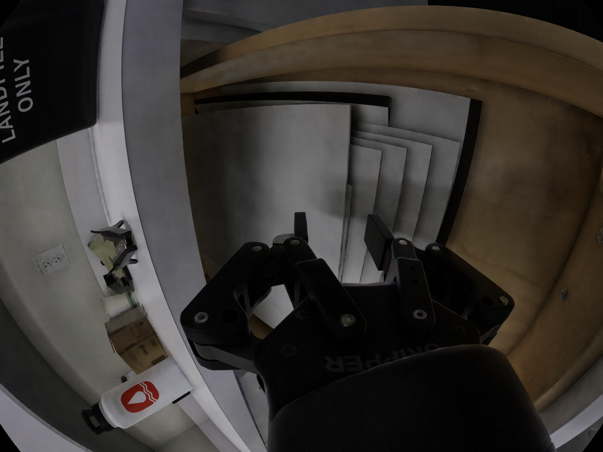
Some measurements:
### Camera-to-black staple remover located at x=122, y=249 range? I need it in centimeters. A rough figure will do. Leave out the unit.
18

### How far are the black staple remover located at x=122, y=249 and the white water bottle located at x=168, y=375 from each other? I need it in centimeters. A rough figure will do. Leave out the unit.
38

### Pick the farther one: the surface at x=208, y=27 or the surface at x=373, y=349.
surface at x=208, y=27

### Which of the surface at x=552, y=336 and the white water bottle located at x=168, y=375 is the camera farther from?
white water bottle located at x=168, y=375

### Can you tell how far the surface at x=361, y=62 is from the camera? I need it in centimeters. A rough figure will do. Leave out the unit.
14

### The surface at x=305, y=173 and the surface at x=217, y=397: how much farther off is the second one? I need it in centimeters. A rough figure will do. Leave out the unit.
4

